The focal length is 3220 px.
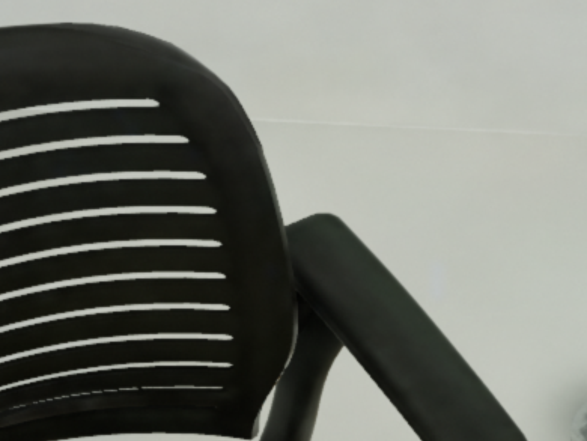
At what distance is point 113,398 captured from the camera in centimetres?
209.1

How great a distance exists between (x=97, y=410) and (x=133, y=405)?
26 mm

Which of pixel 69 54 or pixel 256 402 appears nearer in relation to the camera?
pixel 69 54

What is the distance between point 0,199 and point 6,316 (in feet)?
0.29

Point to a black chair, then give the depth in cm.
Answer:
[333, 297], 202.3 cm

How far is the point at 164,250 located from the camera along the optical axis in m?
2.00

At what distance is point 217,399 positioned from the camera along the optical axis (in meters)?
2.10

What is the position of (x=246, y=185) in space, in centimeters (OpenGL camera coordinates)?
(-2.9, 2.1, -196.9)

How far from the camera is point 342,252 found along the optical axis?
2.05m

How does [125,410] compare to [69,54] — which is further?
[125,410]

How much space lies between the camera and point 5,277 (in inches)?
78.50

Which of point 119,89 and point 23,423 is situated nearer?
point 119,89

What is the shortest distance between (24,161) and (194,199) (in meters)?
0.11

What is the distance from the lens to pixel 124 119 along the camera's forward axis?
1948 millimetres

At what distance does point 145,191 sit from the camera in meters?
1.98

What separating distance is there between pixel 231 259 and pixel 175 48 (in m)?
0.15

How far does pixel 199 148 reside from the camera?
1959 mm

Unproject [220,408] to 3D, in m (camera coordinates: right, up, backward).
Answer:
(-0.048, -0.123, -2.109)
